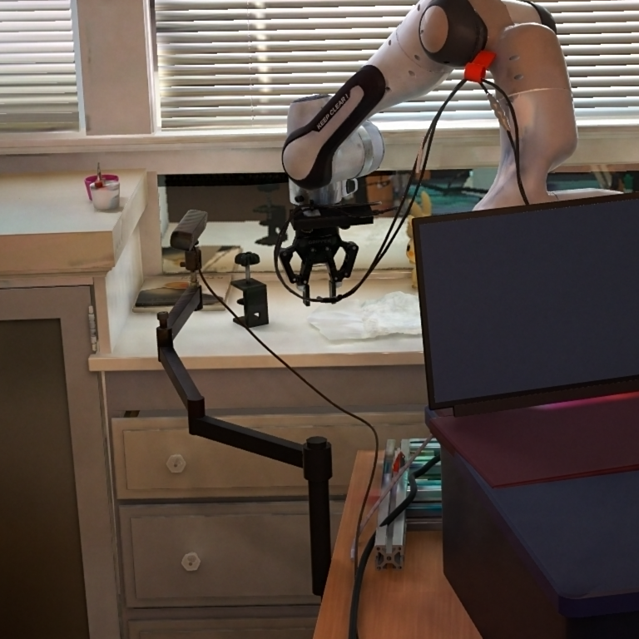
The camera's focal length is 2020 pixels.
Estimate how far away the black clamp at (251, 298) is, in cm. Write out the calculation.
Physical size ≈ 13.0 cm
Endpoints: (240, 252), (258, 326)
Apparent size = √((258 - 240)² + (326 - 252)²) = 76 px
Depth = focal length · physical size / apparent size = 2020 · 13.0 / 76 = 345.5 cm
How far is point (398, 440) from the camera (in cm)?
336.3
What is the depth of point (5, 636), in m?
3.536
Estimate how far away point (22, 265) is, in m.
3.304
